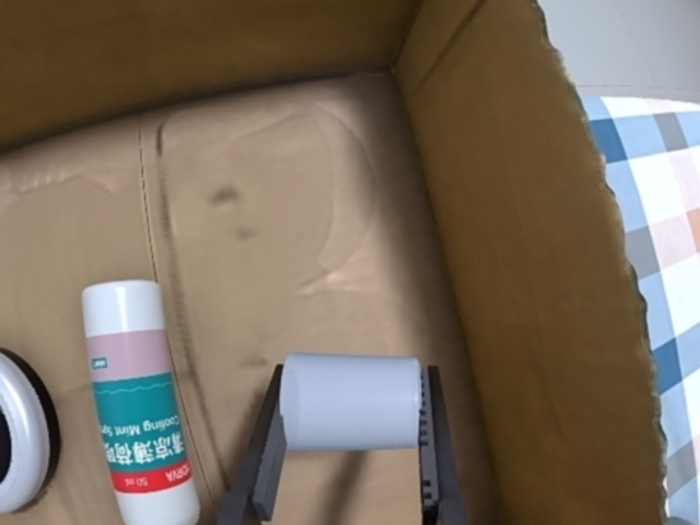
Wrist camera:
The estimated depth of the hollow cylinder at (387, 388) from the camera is one hundred thirty-five millimetres.
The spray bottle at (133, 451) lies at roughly one hundred forty-five millimetres from the camera.
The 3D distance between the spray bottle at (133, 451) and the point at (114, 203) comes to one hundred ten millimetres.
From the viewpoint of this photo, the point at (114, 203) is one hundred ninety-one millimetres away.
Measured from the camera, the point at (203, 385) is one hundred eighty-five millimetres away.
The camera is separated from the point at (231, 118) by two hundred six millimetres.
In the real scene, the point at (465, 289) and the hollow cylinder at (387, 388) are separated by seventy-five millimetres, point to point.
